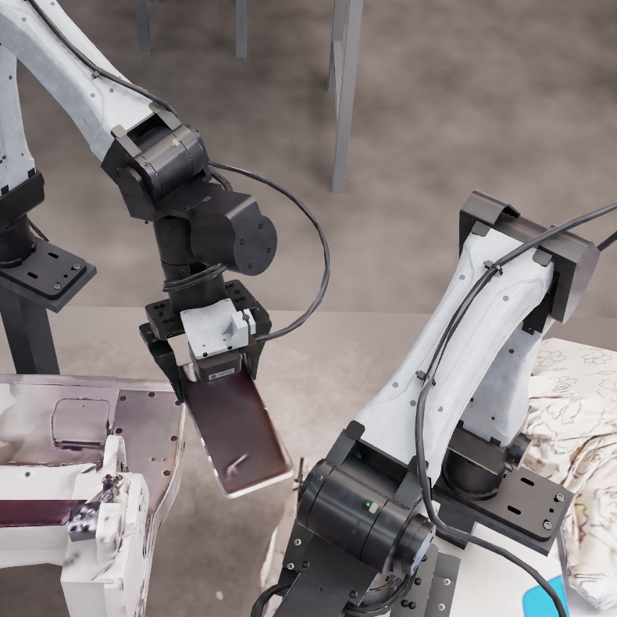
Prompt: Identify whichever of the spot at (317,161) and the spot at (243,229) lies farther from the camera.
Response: spot at (317,161)

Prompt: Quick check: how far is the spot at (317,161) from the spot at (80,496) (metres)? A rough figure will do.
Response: 2.0

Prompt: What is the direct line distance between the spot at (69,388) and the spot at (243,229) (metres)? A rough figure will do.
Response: 0.5

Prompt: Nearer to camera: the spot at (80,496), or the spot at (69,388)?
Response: spot at (80,496)

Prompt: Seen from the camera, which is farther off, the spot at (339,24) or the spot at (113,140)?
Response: spot at (339,24)

